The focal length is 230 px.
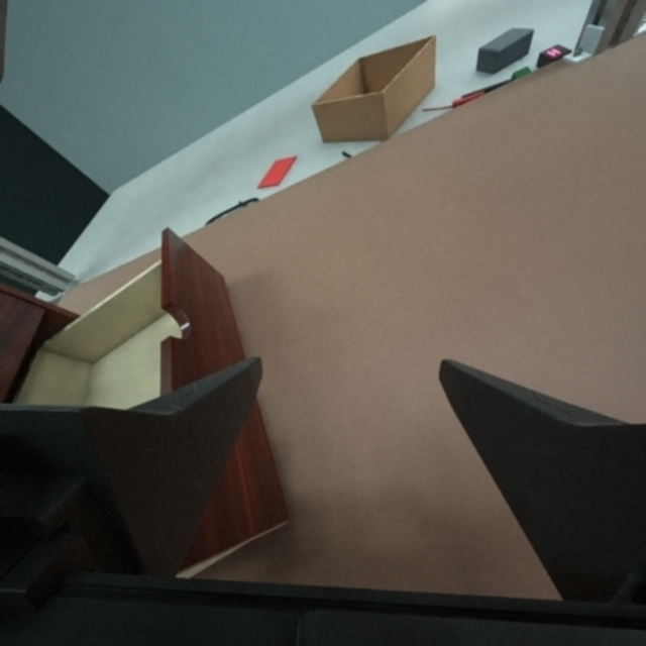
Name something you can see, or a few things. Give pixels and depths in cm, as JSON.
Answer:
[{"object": "flat red rectangle", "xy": [273, 172], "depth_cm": 53.4}, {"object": "carton", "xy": [395, 93], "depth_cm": 38.6}]

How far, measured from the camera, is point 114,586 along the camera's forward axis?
3.6 cm

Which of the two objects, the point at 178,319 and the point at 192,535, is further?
the point at 178,319

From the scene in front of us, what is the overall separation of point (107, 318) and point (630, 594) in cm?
46.3

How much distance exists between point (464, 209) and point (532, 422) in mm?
281

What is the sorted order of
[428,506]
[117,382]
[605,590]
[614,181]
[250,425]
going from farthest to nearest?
1. [117,382]
2. [614,181]
3. [250,425]
4. [428,506]
5. [605,590]

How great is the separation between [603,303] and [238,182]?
0.698m

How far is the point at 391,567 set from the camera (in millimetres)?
150

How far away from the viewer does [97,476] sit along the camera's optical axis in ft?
0.140

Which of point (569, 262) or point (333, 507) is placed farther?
point (569, 262)

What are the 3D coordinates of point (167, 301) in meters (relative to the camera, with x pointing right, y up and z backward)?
(-0.136, 0.019, -0.200)

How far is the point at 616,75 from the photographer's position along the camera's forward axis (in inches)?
10.98

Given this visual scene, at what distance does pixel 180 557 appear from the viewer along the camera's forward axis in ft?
0.204

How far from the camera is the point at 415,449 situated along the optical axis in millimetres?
175

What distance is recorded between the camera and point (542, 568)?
128 mm

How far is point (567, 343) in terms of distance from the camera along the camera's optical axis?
0.562 feet

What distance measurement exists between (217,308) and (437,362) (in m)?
0.243

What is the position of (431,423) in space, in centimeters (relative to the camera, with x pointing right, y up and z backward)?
(8.5, -7.9, -17.9)
